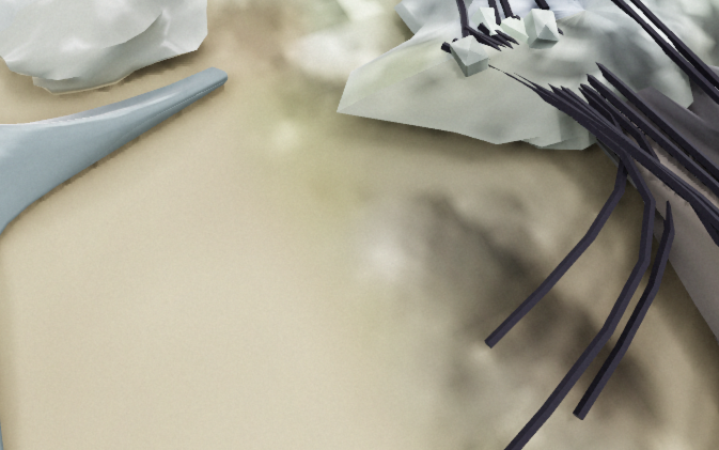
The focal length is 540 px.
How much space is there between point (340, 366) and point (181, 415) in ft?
0.146

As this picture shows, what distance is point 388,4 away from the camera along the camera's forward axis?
0.219 metres

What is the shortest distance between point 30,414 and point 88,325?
0.026 meters

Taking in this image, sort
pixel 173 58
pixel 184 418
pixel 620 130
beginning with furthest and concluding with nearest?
pixel 173 58 > pixel 620 130 > pixel 184 418

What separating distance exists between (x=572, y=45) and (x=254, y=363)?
0.467ft

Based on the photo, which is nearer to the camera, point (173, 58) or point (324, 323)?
point (324, 323)

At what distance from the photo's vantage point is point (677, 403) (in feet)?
0.503

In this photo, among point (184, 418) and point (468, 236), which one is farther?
point (468, 236)

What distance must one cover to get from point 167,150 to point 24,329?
7.1 cm

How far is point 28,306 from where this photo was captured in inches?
6.12

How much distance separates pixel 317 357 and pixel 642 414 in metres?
0.086

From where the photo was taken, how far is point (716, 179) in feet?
0.545

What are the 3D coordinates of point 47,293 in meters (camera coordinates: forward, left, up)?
(0.157, 0.094, -0.021)

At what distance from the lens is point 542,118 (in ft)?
0.575

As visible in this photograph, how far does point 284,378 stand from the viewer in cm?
15.0

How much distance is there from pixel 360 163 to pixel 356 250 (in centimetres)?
3.2

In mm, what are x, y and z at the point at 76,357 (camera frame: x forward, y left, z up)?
(150, 80, -37)

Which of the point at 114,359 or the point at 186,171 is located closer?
the point at 114,359

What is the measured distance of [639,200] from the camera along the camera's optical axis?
0.182 meters

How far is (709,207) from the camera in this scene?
0.521 feet

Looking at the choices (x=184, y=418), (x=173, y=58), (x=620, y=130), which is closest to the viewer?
(x=184, y=418)

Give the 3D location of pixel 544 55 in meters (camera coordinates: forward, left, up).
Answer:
(0.179, -0.060, 0.056)

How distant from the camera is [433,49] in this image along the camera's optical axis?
0.183 metres
